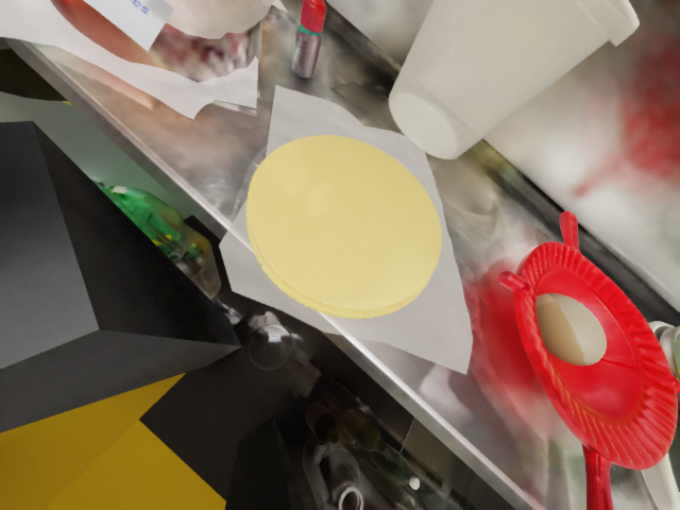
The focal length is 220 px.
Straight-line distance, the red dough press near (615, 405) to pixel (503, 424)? 9.9 centimeters
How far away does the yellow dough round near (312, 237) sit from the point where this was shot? 14.6 centimeters
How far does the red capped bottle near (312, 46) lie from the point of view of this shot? 20.6 centimeters
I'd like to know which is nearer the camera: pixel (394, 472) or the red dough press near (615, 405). The red dough press near (615, 405)
